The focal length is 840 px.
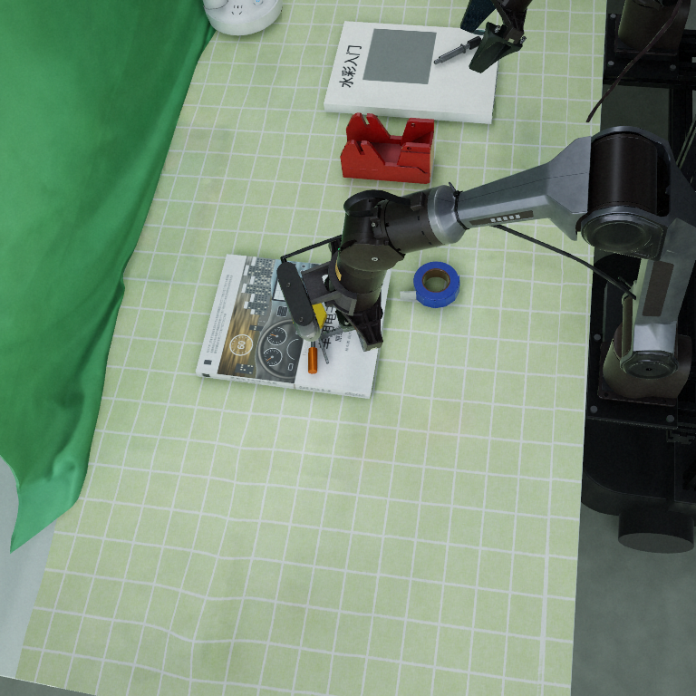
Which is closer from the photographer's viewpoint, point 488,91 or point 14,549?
point 14,549

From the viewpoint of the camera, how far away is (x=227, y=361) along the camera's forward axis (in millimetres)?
1128

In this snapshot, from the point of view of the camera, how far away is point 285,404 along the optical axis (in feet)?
3.645

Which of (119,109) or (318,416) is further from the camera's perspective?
(119,109)

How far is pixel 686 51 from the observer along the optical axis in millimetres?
1368

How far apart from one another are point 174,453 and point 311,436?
0.180 meters

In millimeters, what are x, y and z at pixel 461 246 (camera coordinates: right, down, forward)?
(162, -144, 1198)

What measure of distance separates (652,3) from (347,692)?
40.83 inches

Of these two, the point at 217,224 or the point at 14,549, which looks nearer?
the point at 14,549

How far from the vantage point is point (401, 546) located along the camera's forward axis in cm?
101.4

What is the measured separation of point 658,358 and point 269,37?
87.3 cm

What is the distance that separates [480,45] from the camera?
1132 millimetres

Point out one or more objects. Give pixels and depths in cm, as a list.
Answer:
- roll [433,302]: 114.2 cm
- housing [414,145]: 118.5 cm

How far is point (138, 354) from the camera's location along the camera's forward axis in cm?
116.5

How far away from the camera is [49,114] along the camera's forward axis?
1014 mm

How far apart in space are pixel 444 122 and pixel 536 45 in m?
0.217

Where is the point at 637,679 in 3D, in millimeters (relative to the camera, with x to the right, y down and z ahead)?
(553, 633, 1605)

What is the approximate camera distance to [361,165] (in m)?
1.238
